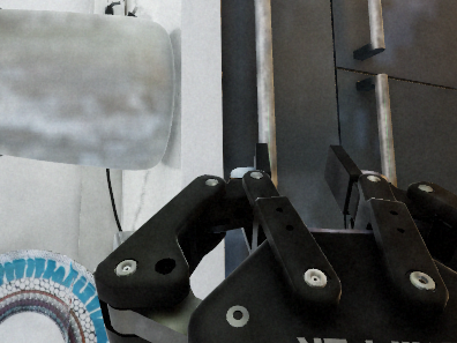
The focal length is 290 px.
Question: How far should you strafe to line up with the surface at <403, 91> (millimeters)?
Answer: 187 mm right

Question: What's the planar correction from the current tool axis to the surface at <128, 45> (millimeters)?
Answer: 127 mm left and 55 mm up

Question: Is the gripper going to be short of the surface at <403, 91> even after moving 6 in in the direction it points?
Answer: Yes

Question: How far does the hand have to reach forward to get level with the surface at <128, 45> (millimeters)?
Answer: Roughly 97 mm

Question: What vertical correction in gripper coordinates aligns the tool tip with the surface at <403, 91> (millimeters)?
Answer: 17 mm down

